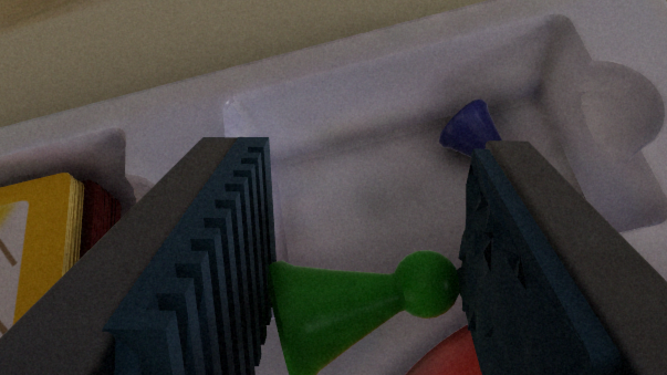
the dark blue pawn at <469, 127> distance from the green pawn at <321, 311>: 0.088 metres
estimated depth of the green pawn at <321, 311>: 0.070 metres
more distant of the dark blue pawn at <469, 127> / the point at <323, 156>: the point at <323, 156>
